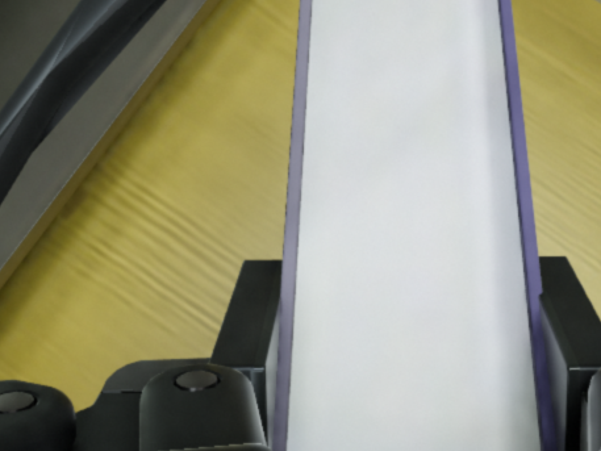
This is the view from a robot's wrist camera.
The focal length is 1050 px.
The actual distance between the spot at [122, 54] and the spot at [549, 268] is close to 34.7 cm.
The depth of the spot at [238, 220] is 58.1 cm.
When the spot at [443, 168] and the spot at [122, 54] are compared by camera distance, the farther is the spot at [122, 54].
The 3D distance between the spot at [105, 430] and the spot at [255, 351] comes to 2.0 cm.
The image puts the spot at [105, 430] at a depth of 11.3 cm.
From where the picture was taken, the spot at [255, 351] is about 12.4 cm away.
